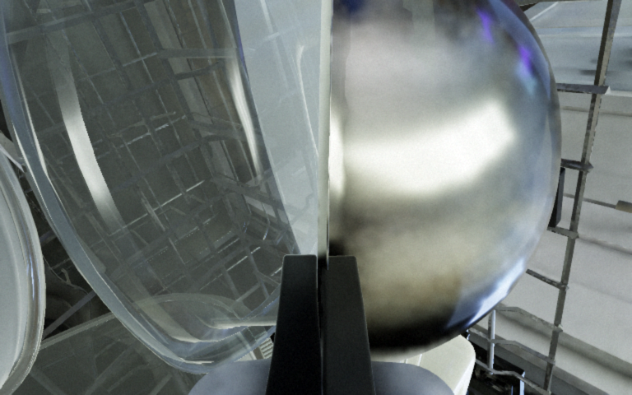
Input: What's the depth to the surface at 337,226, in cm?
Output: About 8.3cm from the camera.
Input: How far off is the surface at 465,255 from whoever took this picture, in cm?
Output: Roughly 9.5cm.
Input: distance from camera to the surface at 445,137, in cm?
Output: Estimated at 8.6cm.
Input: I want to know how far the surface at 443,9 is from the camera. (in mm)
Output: 91mm.
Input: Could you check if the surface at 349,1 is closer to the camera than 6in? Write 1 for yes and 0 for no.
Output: 1
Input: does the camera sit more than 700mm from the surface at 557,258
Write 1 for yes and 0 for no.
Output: 0
